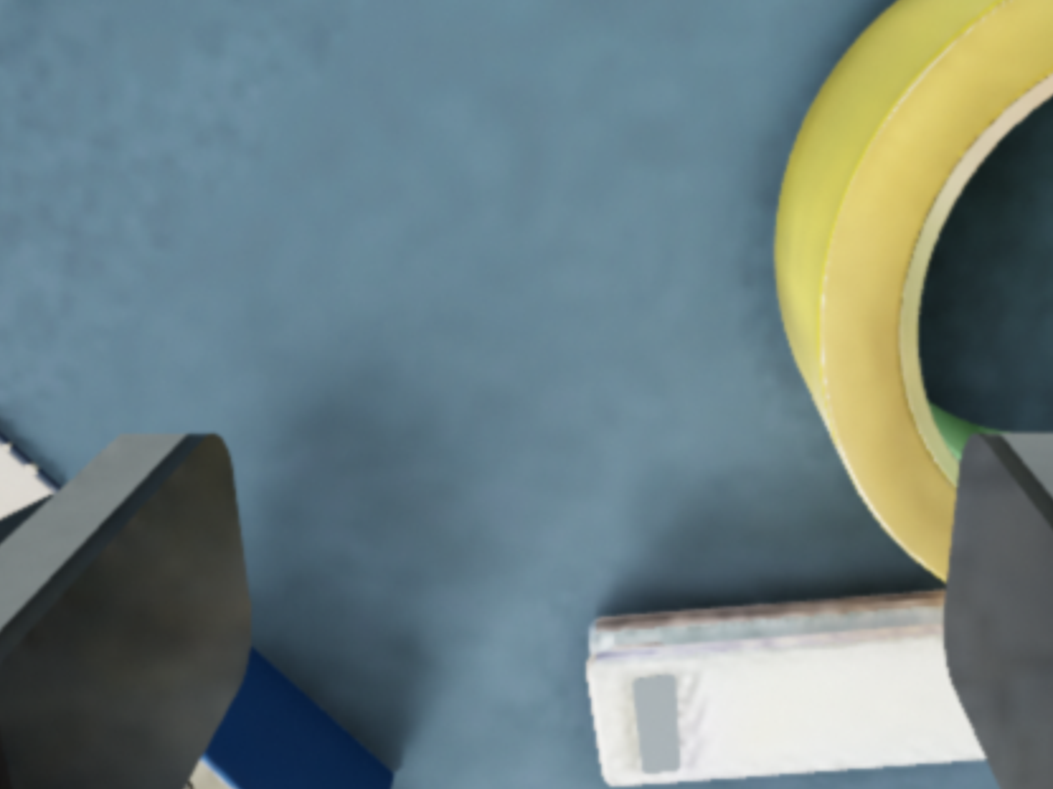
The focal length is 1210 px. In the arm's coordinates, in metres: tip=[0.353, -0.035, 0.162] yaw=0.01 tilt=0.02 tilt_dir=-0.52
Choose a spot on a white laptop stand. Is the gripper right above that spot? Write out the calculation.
White laptop stand: at (671, 696)
Where the gripper would land: (597, 213)
Gap right in the picture ≈ 0.013 m
Gap up in the picture ≈ -0.091 m
Picture right, in the arm's axes = (cos(yaw), sin(yaw)) = (cos(0.01), sin(0.01)) = (1.000, 0.010)
Picture up, in the arm's axes = (-sin(yaw), cos(yaw)) = (-0.010, 1.000)
Move = gap right × picture right + gap up × picture up = 0.013 × (1.000, 0.010) + (-0.091) × (-0.010, 1.000) = (0.014, -0.091) m
Target = tip + move = (0.353, -0.035) + (0.014, -0.091) = (0.367, -0.126) m
Length of the move = √(0.014² + (-0.091)²) = 0.092 m
Lined up (within 0.02 m)? 0.092 ≥ 0.02, so no
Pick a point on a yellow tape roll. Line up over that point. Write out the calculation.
Yellow tape roll: at (889, 138)
Where the gripper would land: (597, 213)
Gap right in the picture ≈ 0.041 m
Gap up in the picture ≈ 0.020 m
Picture right, in the arm's axes = (cos(yaw), sin(yaw)) = (cos(0.01), sin(0.01)) = (1.000, 0.010)
Picture up, in the arm's axes = (-sin(yaw), cos(yaw)) = (-0.010, 1.000)
Move = gap right × picture right + gap up × picture up = 0.041 × (1.000, 0.010) + 0.020 × (-0.010, 1.000) = (0.041, 0.020) m
Target = tip + move = (0.353, -0.035) + (0.041, 0.020) = (0.394, -0.015) m
Length of the move = √(0.041² + 0.020²) = 0.046 m
Lined up before the move (within 0.02 m)? 0.046 ≥ 0.02, so no
